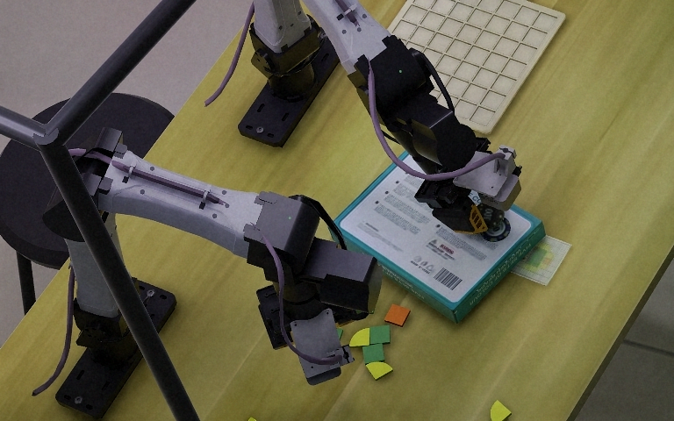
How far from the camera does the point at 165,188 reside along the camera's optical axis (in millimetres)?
2519

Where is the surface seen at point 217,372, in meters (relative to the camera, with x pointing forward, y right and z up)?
(2.890, -0.154, -0.208)

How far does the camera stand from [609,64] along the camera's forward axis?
3050 millimetres

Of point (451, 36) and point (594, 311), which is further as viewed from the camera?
point (451, 36)

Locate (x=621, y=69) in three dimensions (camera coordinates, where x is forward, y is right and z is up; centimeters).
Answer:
(304.2, 38.5, 19.0)

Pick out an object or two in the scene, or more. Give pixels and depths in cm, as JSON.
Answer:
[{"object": "teal game box", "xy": [472, 301], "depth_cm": 285.7}, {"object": "orange square tile", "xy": [399, 318], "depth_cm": 287.8}, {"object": "pattern card", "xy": [535, 268], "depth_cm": 288.6}, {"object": "yellow quarter circle tile", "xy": [382, 371], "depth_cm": 283.8}]

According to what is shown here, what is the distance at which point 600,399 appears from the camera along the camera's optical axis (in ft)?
11.84

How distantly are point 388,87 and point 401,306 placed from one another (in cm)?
32.4

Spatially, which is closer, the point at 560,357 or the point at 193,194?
the point at 193,194

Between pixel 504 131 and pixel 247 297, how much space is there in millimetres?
413

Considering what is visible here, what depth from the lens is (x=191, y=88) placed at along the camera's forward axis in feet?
13.56

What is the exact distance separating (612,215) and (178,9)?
114.6cm

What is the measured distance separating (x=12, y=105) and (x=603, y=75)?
1498 mm

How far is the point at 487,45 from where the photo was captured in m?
3.10

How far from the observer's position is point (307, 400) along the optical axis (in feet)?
9.32

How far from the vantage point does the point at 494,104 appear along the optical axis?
9.989ft

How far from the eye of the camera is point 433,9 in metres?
3.16
